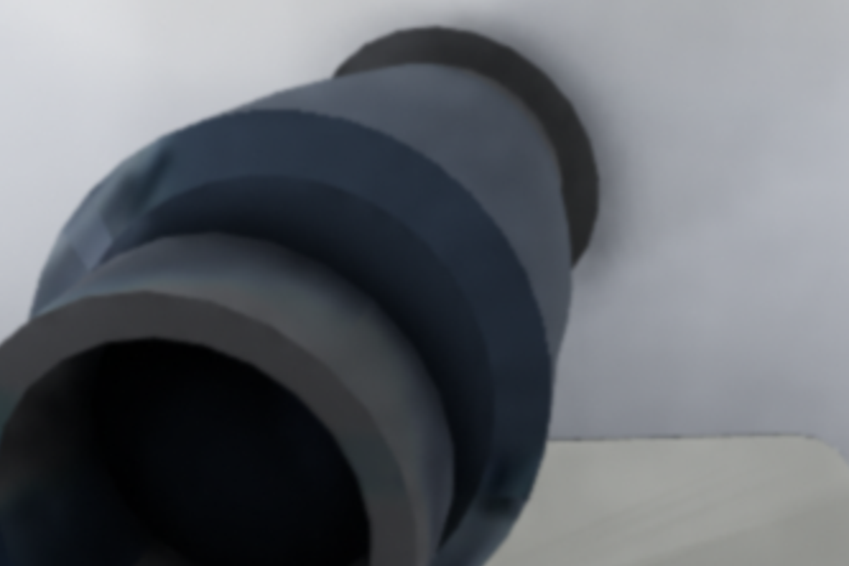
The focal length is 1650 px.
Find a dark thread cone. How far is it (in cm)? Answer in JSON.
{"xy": [261, 281], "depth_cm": 9.9}
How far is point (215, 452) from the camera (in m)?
0.112
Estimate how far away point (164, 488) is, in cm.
11.2
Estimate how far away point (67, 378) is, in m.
0.104
